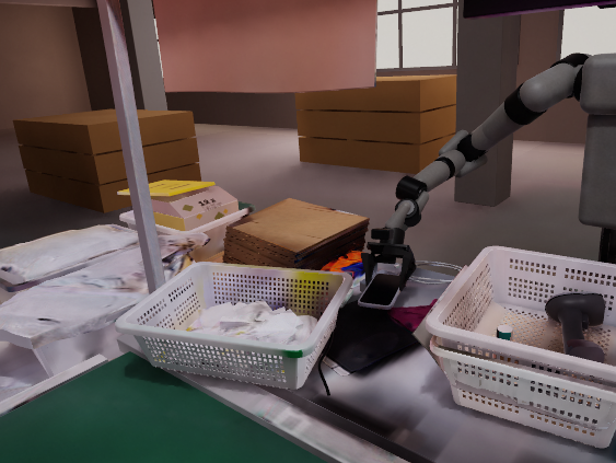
> I'm trying to figure out if the dark grey barcode scanner at column 567, row 312 or the phone at column 383, row 285 is closer to the camera. Which?
the dark grey barcode scanner
> the point at column 274, row 252 vs the point at column 178, row 72, which is further away
the point at column 274, row 252
> Tell me how far into the scene the white scrap basket at column 202, row 284 sits, measured from the camera. (in cm)
around 120.0 cm
> The point at column 230, row 240 closer than the point at column 67, row 380? Yes or no?
no
> What's the camera depth reading for the point at column 429, row 181, in cm?
around 123.7 cm
> Which is nearer to the camera, would you say: the point at column 401, row 408 or the point at column 164, row 296?
the point at column 401, row 408
> Judging from the image, how far is the phone at column 383, row 285 from the dark grey barcode scanner at column 567, row 312, in cm?
around 39.6 cm
